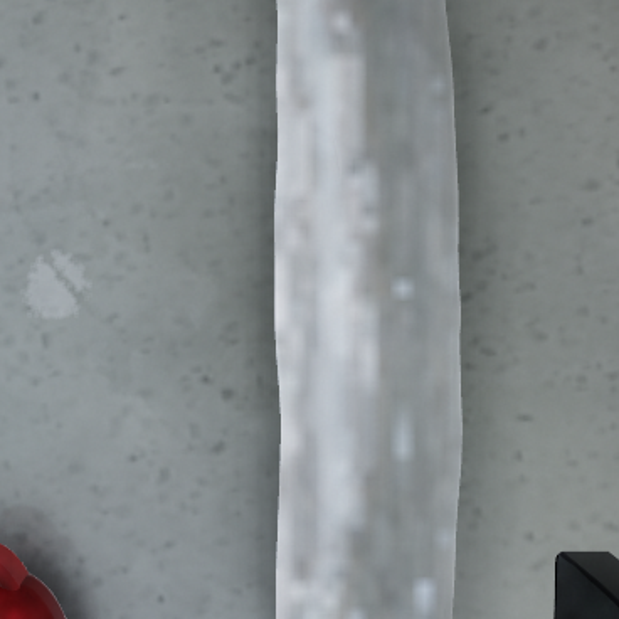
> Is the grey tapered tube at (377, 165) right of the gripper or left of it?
right
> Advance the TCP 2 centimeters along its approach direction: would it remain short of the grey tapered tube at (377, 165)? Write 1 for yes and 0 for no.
1
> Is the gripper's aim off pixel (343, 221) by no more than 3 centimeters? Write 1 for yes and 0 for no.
0
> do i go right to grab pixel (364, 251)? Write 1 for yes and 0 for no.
1
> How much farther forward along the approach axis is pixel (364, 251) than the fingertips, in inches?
approx. 2 inches
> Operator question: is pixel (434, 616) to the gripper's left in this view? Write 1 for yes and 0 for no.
0
